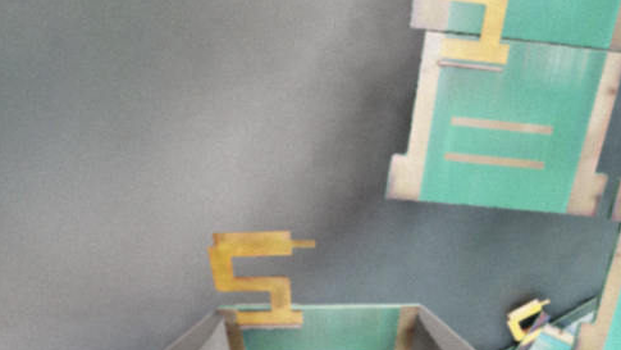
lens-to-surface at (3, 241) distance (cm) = 18.6
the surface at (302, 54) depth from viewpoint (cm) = 16.9
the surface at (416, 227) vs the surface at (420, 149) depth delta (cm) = 8.4
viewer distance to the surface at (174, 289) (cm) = 19.2
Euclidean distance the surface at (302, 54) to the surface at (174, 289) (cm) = 11.2
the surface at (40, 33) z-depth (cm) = 16.7
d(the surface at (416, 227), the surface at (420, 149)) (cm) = 9.1
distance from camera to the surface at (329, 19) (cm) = 16.7
